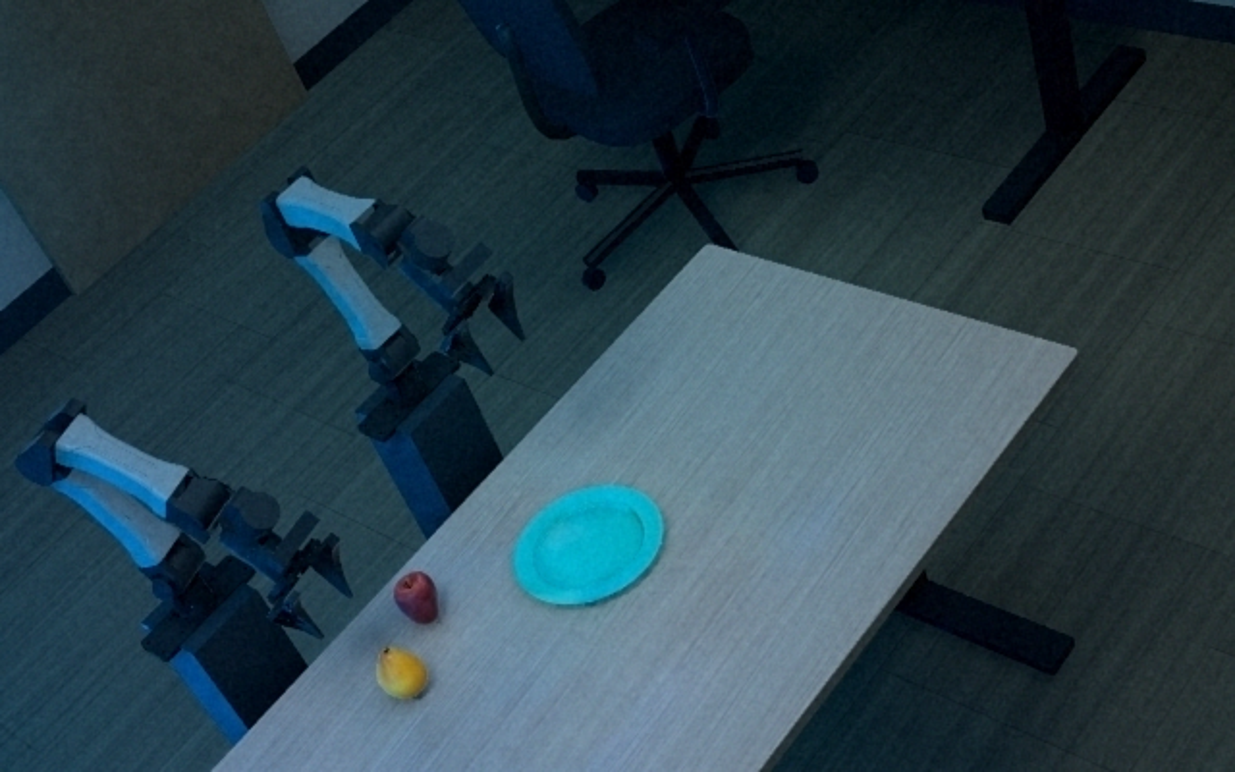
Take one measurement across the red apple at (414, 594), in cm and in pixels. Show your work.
Actual size ≈ 8.3 cm
Opposite edges: (405, 575), (429, 623)
Size in pixels = √((429 - 405)² + (623 - 575)²) = 54 px
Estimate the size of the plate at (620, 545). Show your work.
Actual size ≈ 24.8 cm
Opposite edges: (517, 580), (659, 509)
Size in pixels = √((659 - 517)² + (580 - 509)²) = 159 px
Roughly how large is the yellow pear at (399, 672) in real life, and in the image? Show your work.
Actual size ≈ 7.7 cm
Opposite edges: (376, 665), (426, 682)
Size in pixels = √((426 - 376)² + (682 - 665)²) = 53 px
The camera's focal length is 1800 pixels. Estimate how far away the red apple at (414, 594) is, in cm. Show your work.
Depth = focal length × actual size / size in pixels = 1800 × 8.3 / 54 = 276.7 cm
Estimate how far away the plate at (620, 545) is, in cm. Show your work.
Depth = focal length × actual size / size in pixels = 1800 × 24.8 / 159 = 280.8 cm
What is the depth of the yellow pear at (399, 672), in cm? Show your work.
Depth = focal length × actual size / size in pixels = 1800 × 7.7 / 53 = 261.5 cm
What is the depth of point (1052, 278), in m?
3.942
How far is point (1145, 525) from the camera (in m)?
3.388
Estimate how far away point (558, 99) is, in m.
4.152
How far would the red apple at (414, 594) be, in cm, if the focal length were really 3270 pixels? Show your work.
Depth = focal length × actual size / size in pixels = 3270 × 8.3 / 54 = 502.6 cm
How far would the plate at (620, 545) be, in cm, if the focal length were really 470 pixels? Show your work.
Depth = focal length × actual size / size in pixels = 470 × 24.8 / 159 = 73.3 cm
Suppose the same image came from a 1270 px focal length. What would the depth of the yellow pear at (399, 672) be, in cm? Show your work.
Depth = focal length × actual size / size in pixels = 1270 × 7.7 / 53 = 184.5 cm
